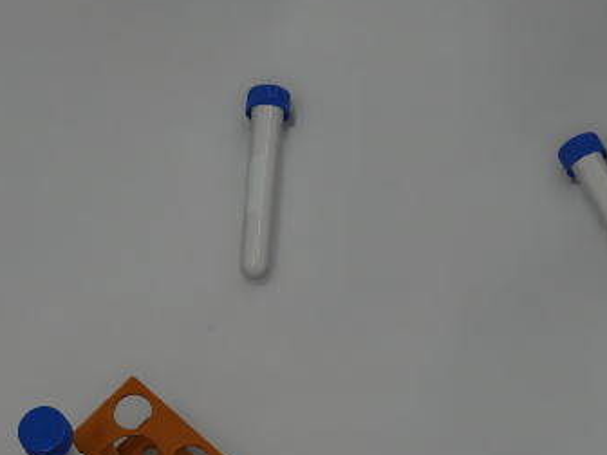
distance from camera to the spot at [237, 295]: 108.1 cm.
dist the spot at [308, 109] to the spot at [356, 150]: 3.5 cm.
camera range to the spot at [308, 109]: 112.5 cm.
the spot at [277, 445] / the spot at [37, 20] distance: 27.2 cm.
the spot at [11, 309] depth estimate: 109.0 cm.
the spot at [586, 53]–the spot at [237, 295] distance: 21.2 cm.
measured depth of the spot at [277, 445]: 104.3 cm.
